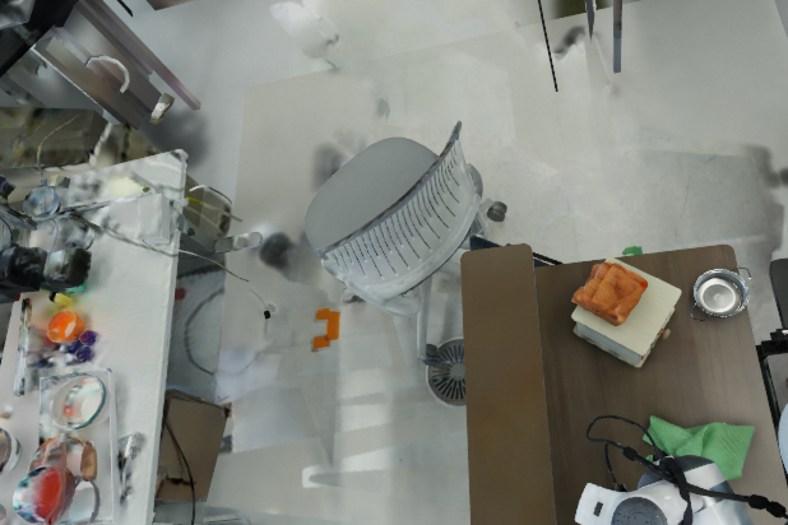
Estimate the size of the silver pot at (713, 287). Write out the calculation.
Actual size ≈ 10.2 cm
Edge pixels: (717, 268), (723, 318)
Size in pixels = sqrt((723 - 717)^2 + (318 - 268)^2) = 50 px
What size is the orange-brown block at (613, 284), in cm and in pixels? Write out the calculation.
Actual size ≈ 10.5 cm
Edge pixels: (596, 315), (624, 266)
Size in pixels = sqrt((624 - 596)^2 + (315 - 266)^2) = 56 px
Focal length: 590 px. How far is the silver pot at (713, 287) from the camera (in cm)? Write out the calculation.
Distance = focal length * actual size / size in pixels = 590 * 10.2 / 50 = 120.4 cm
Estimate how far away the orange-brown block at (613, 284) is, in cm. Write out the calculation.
Distance = focal length * actual size / size in pixels = 590 * 10.5 / 56 = 110.6 cm
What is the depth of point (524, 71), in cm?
238.2
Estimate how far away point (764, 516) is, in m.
1.039
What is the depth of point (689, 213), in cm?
200.7
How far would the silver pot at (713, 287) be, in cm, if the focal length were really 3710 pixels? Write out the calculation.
Distance = focal length * actual size / size in pixels = 3710 * 10.2 / 50 = 756.8 cm
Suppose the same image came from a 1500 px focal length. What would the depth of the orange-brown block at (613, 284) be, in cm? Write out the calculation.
Distance = focal length * actual size / size in pixels = 1500 * 10.5 / 56 = 281.2 cm
